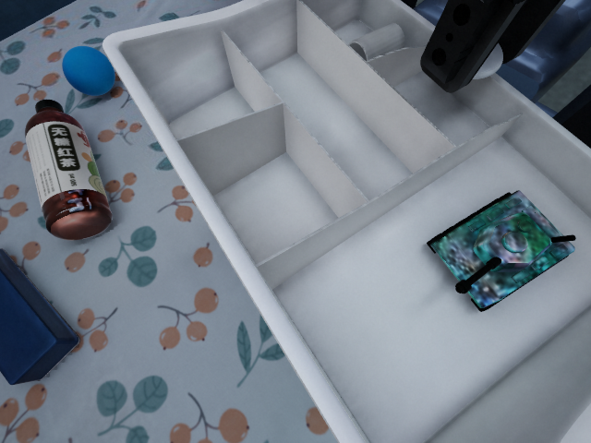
- lens-to-dark blue box near (3, 327) distance: 289 millimetres.
- lens-to-brown tea bottle near (45, 134) distance: 338 millimetres.
- the blue ball near (89, 62) farther than the white divided tray near (333, 60) by: 223 millimetres.
